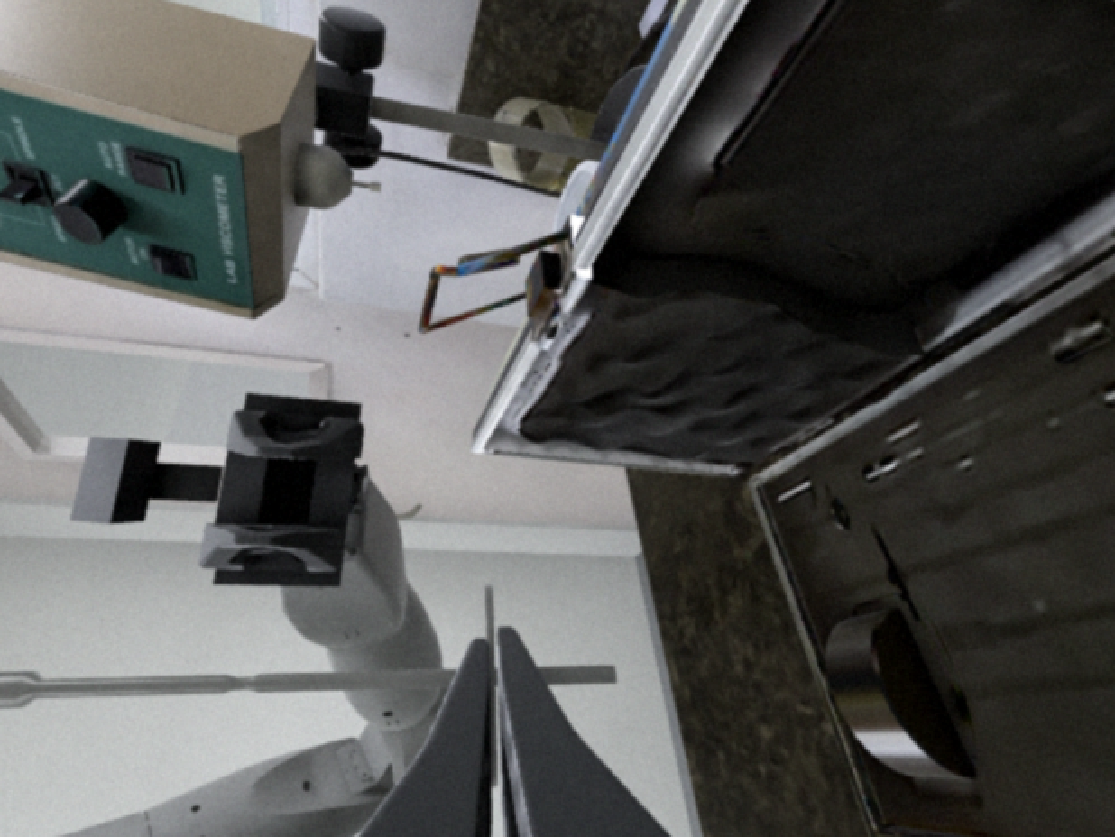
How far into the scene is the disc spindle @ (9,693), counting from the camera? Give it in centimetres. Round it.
10 cm
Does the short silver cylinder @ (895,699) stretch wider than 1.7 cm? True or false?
true
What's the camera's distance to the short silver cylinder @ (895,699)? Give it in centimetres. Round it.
17 cm
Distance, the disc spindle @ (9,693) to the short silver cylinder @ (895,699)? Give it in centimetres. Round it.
23 cm
